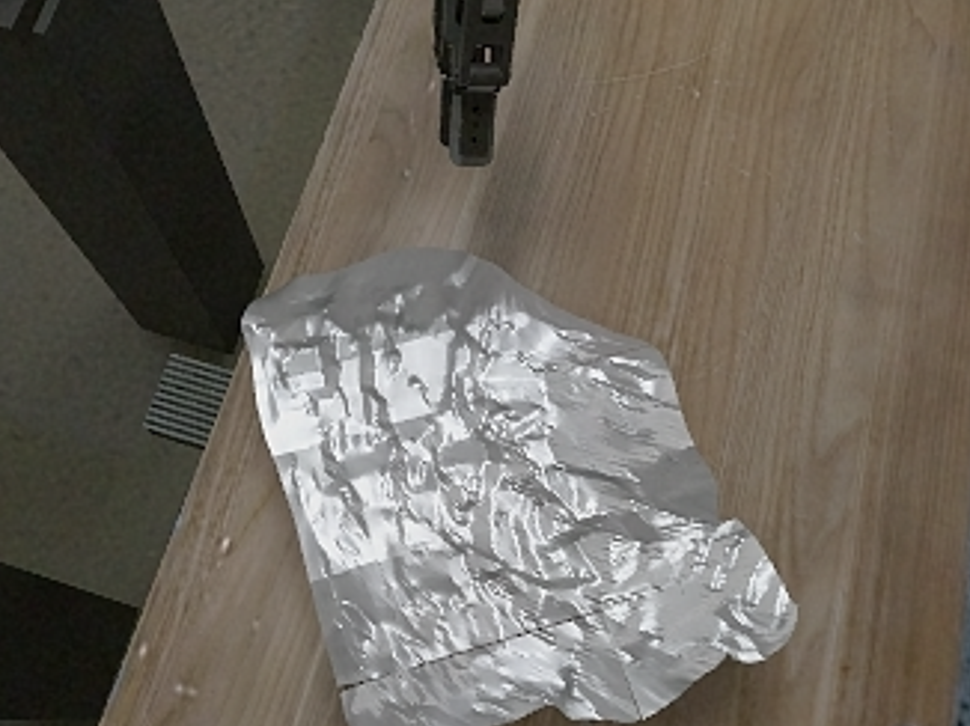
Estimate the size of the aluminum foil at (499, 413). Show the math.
True size ≈ 26.4 cm
Endpoints: (452, 250), (587, 717)
Size in pixels = √((587 - 452)² + (717 - 250)²) = 486 px
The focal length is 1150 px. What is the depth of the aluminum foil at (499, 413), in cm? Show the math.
Depth = focal length × true size / size in pixels = 1150 × 26.4 / 486 = 62.5 cm
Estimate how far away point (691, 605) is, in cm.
59.7
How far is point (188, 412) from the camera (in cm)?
122.7
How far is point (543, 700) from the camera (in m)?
0.58
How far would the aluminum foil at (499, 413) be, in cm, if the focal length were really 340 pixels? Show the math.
Depth = focal length × true size / size in pixels = 340 × 26.4 / 486 = 18.5 cm
